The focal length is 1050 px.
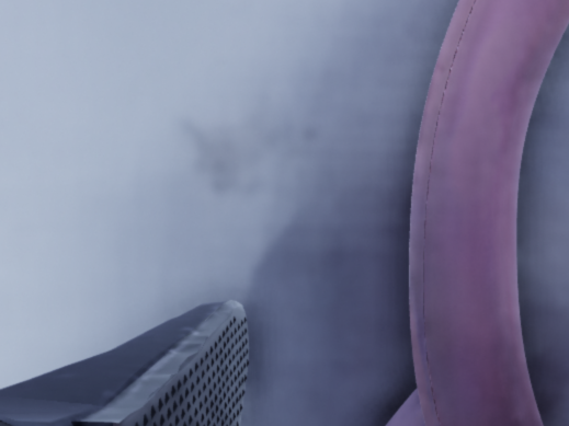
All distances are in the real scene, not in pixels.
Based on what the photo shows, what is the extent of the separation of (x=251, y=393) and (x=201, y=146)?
39 millimetres

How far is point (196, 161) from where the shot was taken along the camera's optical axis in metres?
0.165

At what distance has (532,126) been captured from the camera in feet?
0.527

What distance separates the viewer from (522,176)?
0.161 meters

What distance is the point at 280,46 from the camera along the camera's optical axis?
163 millimetres

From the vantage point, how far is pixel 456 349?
134 mm

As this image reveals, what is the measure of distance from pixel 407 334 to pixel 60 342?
2.12 inches

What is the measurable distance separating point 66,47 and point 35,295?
39mm

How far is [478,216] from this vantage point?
0.134 m

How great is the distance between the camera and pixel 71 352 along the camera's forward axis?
169 mm

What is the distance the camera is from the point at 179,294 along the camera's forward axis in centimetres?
16.7

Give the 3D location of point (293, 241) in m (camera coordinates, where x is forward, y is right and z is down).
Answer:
(0.165, 0.001, 0.004)

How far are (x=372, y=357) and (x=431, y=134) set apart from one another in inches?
1.81

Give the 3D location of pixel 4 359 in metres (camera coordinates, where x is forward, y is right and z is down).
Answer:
(0.169, -0.043, 0.023)

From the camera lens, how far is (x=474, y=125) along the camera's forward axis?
0.132 metres

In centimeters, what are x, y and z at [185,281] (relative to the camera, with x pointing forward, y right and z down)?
(16.7, -1.5, 1.1)
